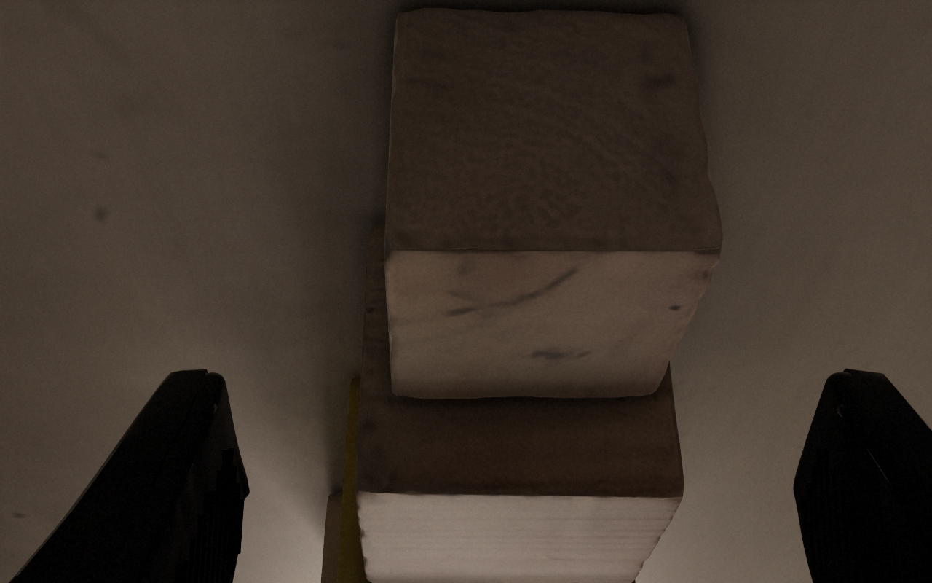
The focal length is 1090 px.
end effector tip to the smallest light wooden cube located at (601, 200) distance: 3.1 centimeters
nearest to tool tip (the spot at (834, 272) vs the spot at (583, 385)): the spot at (583, 385)
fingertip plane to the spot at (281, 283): 7.1 centimeters
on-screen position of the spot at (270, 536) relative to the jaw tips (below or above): below
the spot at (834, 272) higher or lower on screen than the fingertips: higher
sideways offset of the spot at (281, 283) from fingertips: 4.2 centimeters left
